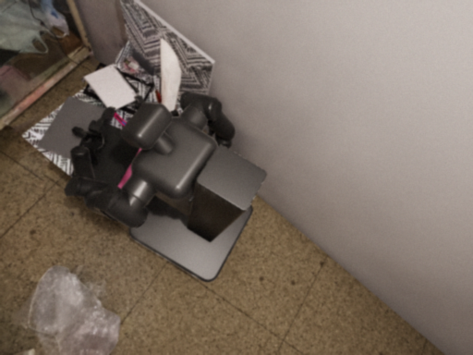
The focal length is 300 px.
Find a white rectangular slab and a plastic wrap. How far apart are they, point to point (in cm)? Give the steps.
White rectangular slab: at (114, 91), depth ≈ 159.5 cm
Plastic wrap: at (61, 314), depth ≈ 177.9 cm
Difference across the image ≈ 134.7 cm
Depth difference = 177.9 - 159.5 = 18.4 cm
Total distance = sqrt(difference across the image^2 + depth difference^2) = sqrt(134.7^2 + 18.4^2) = 136.0 cm
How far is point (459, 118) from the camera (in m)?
0.856
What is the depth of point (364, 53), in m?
0.898
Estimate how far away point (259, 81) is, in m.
1.316
